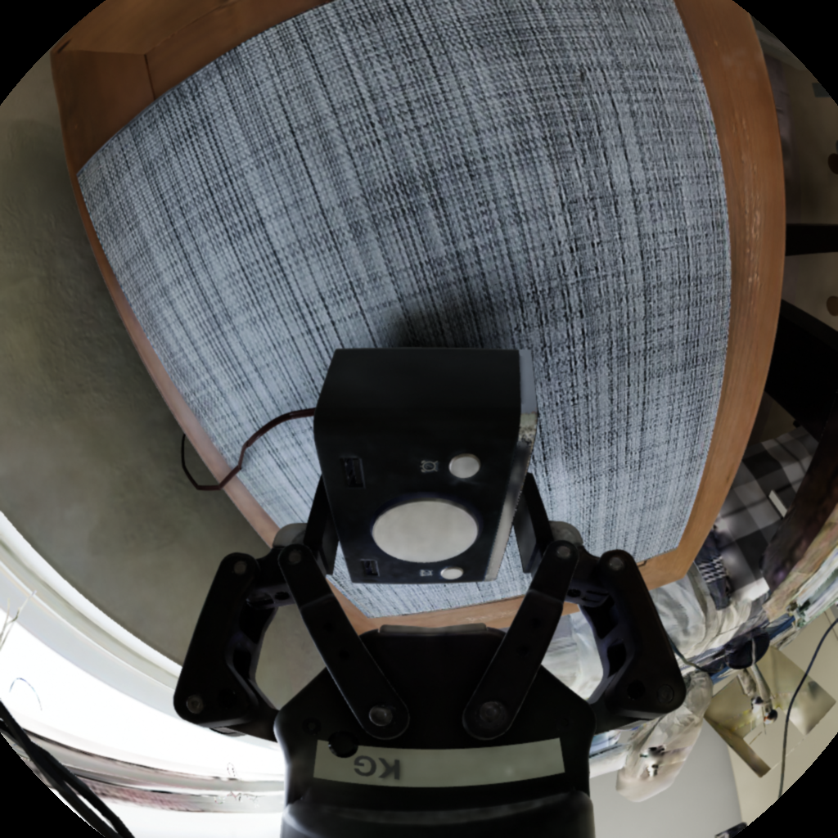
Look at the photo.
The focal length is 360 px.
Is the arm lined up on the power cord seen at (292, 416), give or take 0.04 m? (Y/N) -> N
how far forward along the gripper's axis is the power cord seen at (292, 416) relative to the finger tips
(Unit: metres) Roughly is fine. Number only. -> 0.03
